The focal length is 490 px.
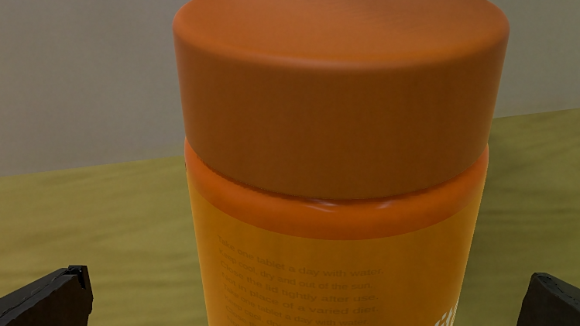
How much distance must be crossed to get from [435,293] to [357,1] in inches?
1.87

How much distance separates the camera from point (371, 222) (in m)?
0.065

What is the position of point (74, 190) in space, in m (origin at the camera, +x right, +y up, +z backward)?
(-0.093, -0.012, -0.213)

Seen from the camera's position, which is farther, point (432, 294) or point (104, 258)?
point (104, 258)

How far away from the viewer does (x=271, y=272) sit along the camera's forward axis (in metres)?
0.071

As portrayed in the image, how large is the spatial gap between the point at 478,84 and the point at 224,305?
5.3 centimetres

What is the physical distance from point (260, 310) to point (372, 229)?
0.079 feet

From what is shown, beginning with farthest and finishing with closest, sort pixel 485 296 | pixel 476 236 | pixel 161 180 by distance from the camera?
pixel 161 180, pixel 476 236, pixel 485 296

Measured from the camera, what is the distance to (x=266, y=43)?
0.059 m

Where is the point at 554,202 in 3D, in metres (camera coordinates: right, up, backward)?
(0.107, -0.016, -0.200)

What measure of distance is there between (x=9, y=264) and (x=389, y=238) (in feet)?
0.515

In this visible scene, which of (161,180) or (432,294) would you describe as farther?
(161,180)

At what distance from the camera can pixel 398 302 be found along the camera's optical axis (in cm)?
7.3

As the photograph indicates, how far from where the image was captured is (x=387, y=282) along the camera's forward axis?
0.070 meters

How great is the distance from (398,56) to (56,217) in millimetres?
179

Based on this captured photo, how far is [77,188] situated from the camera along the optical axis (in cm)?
21.4

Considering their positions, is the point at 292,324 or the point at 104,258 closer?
the point at 292,324

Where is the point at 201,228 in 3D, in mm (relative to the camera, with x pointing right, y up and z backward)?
(-14, -11, -80)

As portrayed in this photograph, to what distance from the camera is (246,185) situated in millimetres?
68

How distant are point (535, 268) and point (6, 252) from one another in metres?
0.186

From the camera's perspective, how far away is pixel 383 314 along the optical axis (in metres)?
0.074

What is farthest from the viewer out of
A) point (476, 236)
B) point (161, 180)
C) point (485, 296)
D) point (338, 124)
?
point (161, 180)

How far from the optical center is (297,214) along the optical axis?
0.065 metres
